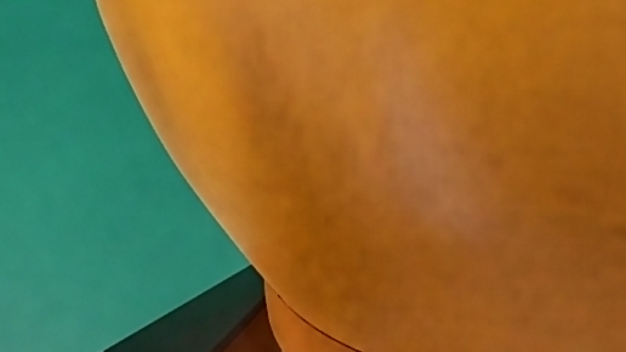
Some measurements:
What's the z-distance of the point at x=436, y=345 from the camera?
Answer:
6.3 centimetres
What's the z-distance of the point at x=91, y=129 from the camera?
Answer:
31.9 centimetres
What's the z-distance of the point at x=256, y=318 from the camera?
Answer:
8.9 centimetres
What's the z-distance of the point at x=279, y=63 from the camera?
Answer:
5.2 centimetres
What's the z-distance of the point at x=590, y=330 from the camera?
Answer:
6.0 centimetres
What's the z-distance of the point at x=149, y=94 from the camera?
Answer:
6.8 centimetres
